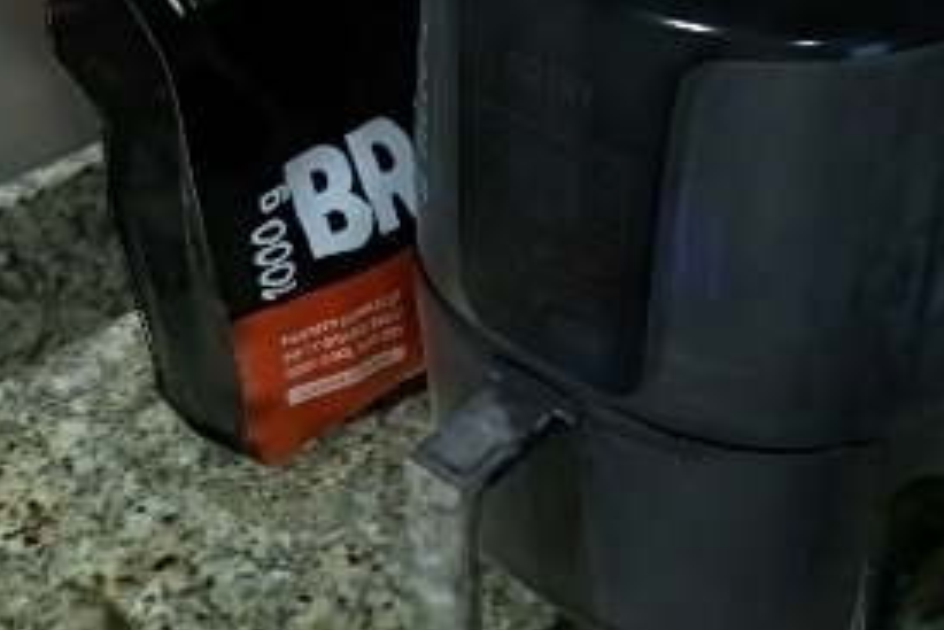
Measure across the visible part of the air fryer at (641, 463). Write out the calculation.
True size ≈ 17.4 cm
Endpoints: (407, 456), (874, 471)
Apparent size = √((874 − 407)² + (471 − 456)²) = 467 px
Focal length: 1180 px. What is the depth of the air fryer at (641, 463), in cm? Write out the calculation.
Depth = focal length × true size / apparent size = 1180 × 17.4 / 467 = 44.0 cm
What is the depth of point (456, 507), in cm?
43.5
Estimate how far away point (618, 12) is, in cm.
35.4
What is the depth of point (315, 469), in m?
0.655
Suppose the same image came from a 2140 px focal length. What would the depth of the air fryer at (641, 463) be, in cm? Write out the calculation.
Depth = focal length × true size / apparent size = 2140 × 17.4 / 467 = 79.7 cm
